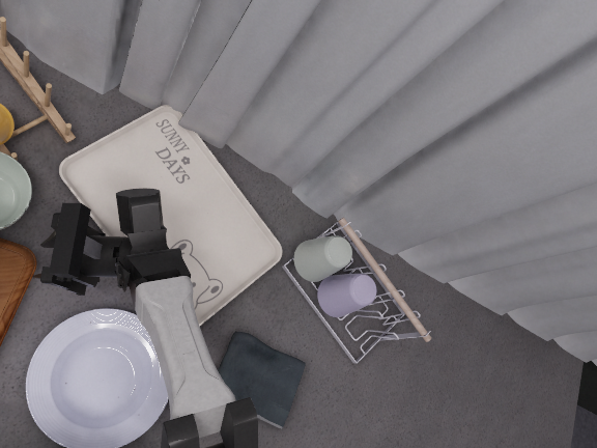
Depth reading at the purple cup located at (x=361, y=290)?
Options: 1.51 meters | 1.00 meters
1.00 meters
Give the depth of the surface at (x=547, y=243) relative to the camera.
Options: 0.56 meters | 0.32 meters | 0.97 meters | 0.18 meters
0.97 meters
Tell me the distance from the viewpoint to the surface at (x=58, y=169).
Options: 0.98 meters | 0.56 meters
0.98 meters
